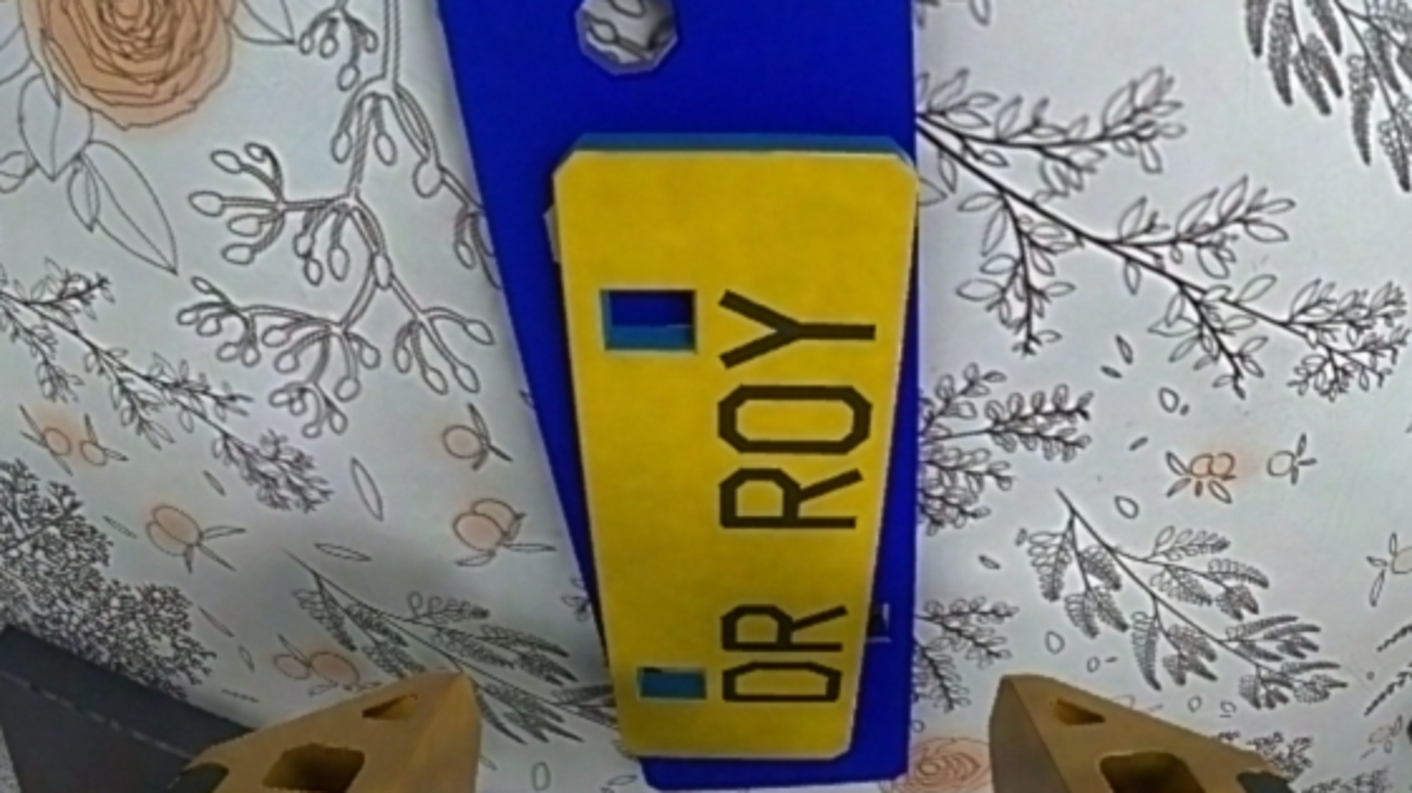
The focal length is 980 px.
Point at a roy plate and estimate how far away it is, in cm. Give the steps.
Position in the image: (786, 363)
Edges: (582, 445), (890, 445)
Size in the image = 890 - 582 = 308 px
Real size ~ 4.5 cm
Distance = focal length * real size / size in the image = 980 * 4.5 / 308 = 14.3 cm
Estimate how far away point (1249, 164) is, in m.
0.129
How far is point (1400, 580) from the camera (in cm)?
18.1
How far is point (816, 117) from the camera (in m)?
0.120
